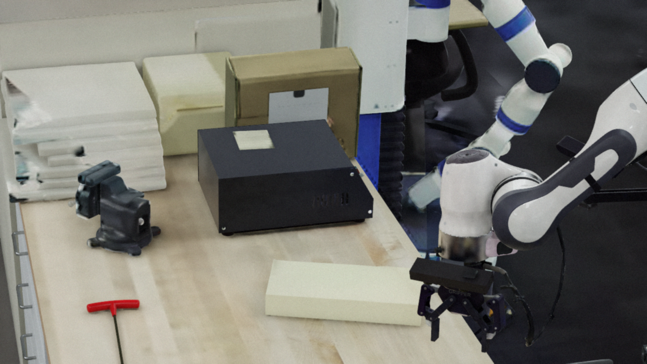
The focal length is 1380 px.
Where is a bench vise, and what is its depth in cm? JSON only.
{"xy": [134, 222], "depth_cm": 292.0}
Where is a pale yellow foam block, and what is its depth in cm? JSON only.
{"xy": [302, 280], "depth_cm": 277.2}
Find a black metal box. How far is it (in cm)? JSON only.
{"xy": [315, 183], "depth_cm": 300.6}
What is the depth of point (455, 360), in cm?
262.5
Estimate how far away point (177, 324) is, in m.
2.704
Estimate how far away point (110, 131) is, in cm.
320.5
